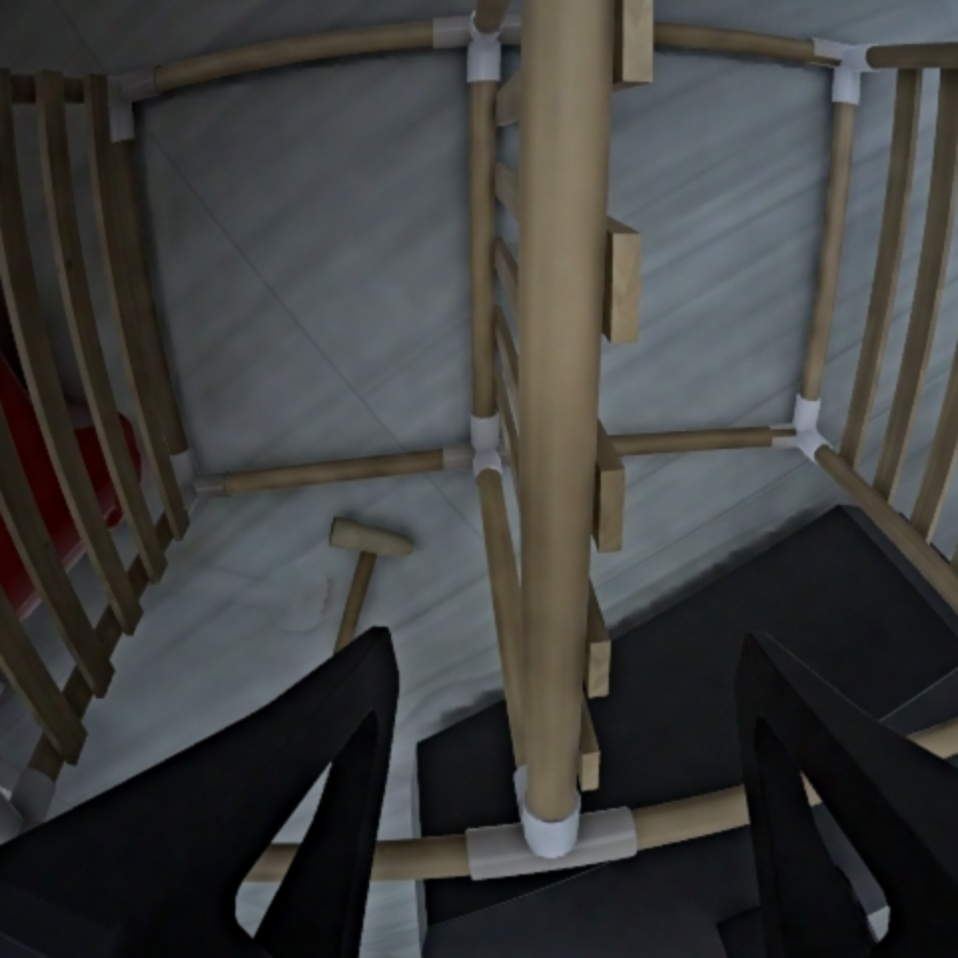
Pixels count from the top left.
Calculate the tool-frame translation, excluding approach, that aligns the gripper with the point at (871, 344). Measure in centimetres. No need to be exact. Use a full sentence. The sideways and vertical offset from the gripper's axis to the point at (871, 344) is 23cm right and 5cm down.
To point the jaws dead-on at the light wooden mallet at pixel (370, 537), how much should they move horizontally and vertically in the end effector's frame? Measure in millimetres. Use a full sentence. In the end effector's frame, pointing the fingers straight at the light wooden mallet at pixel (370, 537) calls for a shift of 167mm left and 211mm down.
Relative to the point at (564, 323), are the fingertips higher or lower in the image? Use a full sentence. The fingertips are lower in the image.
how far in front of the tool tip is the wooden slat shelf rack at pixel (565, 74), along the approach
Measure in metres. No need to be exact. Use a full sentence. Counting only the direction the gripper points, the wooden slat shelf rack at pixel (565, 74) is ahead of the jaw tips by 0.04m.
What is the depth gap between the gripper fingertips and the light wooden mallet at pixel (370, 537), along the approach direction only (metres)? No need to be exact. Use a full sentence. Measured along the approach axis, the fingertips are short of the light wooden mallet at pixel (370, 537) by 0.35m.
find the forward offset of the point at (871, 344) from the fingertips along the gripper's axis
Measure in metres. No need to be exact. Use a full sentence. Along the tool axis, the point at (871, 344) sits beyond the tool tip by 0.37m.
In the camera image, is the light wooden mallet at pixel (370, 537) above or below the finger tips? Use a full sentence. The light wooden mallet at pixel (370, 537) appears above the finger tips in the camera image.
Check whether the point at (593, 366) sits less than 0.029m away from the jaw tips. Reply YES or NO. NO
